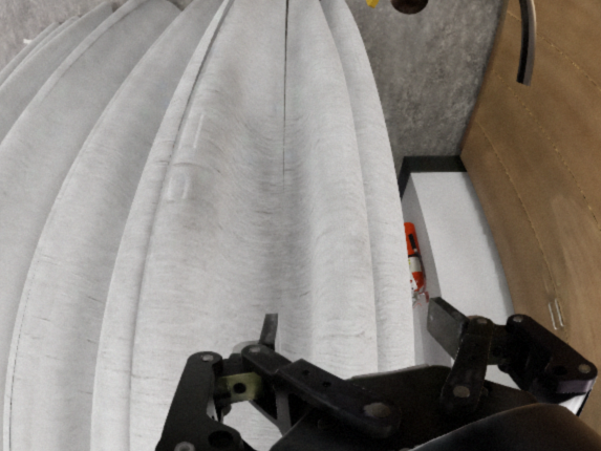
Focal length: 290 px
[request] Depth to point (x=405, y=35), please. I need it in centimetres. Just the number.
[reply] 113.6
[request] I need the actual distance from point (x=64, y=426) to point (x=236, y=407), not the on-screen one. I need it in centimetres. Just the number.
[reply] 27.3
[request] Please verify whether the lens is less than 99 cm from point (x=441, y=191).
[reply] no
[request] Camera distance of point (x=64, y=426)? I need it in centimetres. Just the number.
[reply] 22.3
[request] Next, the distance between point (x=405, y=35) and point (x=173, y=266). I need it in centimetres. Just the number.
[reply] 147.2
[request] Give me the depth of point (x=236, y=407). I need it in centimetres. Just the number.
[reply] 21.8
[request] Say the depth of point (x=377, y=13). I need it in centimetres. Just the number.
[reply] 105.2
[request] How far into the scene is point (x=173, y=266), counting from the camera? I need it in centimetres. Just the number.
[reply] 19.8
